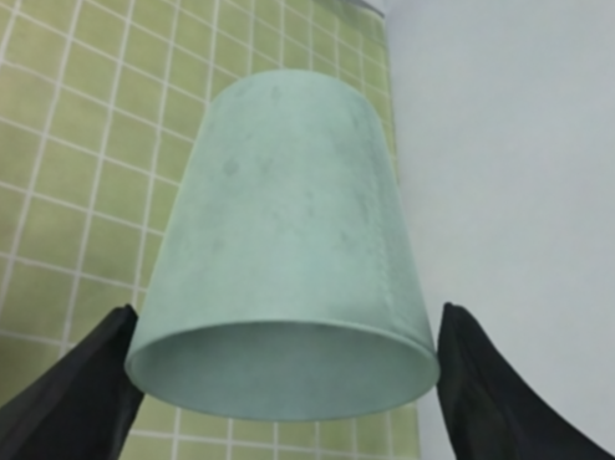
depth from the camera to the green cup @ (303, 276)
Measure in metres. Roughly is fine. Roughly 0.11 m from the viewpoint.
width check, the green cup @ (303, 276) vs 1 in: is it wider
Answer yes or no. Yes.
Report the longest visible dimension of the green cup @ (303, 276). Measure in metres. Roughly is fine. Probably 0.10 m.
